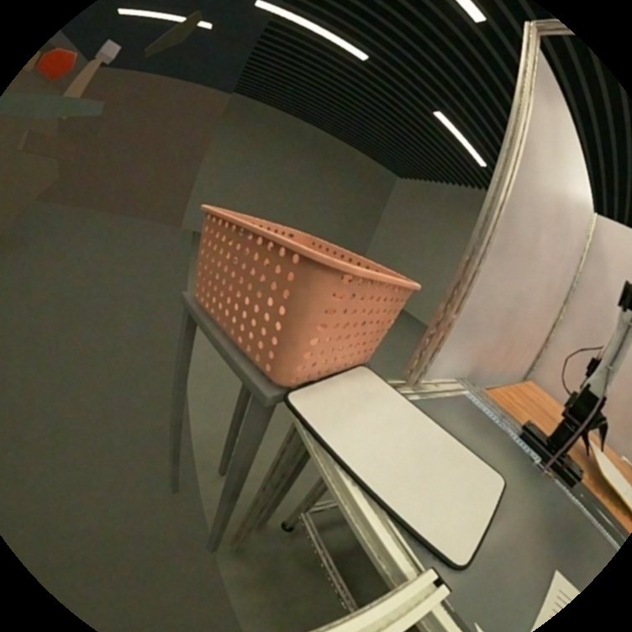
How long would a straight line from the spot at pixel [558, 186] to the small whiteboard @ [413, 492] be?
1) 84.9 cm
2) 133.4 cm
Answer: 1) 84.9 cm
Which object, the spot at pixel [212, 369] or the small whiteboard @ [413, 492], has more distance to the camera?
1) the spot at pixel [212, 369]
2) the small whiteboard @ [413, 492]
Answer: 1) the spot at pixel [212, 369]
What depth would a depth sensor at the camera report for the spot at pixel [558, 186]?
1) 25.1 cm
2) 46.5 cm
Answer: 2) 46.5 cm
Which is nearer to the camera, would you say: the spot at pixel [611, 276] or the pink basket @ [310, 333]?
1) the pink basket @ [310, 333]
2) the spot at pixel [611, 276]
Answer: 1) the pink basket @ [310, 333]
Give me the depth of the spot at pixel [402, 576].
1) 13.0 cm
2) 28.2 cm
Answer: 1) 13.0 cm
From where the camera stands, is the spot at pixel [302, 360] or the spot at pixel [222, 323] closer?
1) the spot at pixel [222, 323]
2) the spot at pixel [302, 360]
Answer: 2) the spot at pixel [302, 360]
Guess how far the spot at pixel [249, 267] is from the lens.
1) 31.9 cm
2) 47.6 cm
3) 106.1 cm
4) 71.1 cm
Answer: 1) 31.9 cm
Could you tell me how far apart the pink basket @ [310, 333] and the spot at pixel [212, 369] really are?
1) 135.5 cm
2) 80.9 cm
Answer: 1) 135.5 cm
